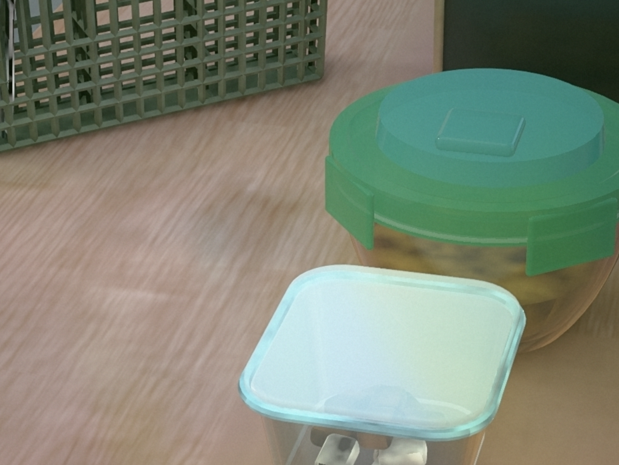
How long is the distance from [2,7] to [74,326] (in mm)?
284

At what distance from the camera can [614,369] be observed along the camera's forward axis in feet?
3.47

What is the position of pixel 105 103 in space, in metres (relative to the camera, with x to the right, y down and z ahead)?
(-0.130, -0.082, 1.308)

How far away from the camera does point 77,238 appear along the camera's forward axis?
1.19m

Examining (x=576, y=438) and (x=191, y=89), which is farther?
(x=191, y=89)

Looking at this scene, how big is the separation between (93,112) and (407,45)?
24.2cm

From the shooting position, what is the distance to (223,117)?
1334mm

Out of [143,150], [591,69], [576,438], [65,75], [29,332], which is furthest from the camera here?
[65,75]

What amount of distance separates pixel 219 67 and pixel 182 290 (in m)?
0.25

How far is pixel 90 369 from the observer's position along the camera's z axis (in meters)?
1.06

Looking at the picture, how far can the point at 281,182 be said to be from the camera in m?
1.25

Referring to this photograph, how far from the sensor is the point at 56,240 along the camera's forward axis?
118.6 centimetres

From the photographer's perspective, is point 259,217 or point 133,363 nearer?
point 133,363

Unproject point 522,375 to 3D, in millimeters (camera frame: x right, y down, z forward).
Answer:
(109, 73, 1054)

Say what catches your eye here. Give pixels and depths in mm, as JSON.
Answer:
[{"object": "cutlery basket", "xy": [199, 79], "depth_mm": 1337}, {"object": "food container", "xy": [375, 348], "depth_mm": 943}, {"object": "utensil", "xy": [9, 9], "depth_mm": 1233}]

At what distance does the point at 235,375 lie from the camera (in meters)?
1.06

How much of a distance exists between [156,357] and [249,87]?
341 mm

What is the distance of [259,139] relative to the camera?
51.36 inches
